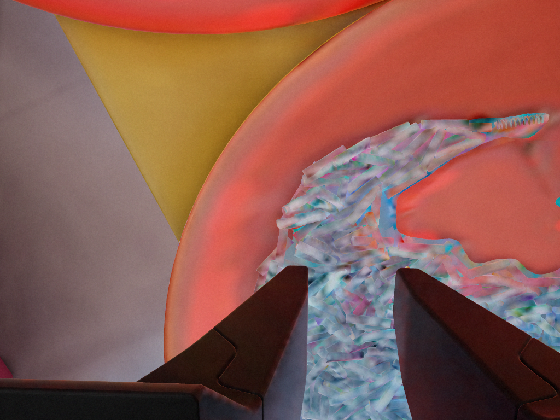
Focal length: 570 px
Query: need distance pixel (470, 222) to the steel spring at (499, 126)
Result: 2.8 cm.
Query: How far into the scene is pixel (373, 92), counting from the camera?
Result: 14.4 cm.
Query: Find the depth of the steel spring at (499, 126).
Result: 15.2 cm.
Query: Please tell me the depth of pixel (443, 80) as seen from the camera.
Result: 14.6 cm.
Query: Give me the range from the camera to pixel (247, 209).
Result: 14.8 cm.
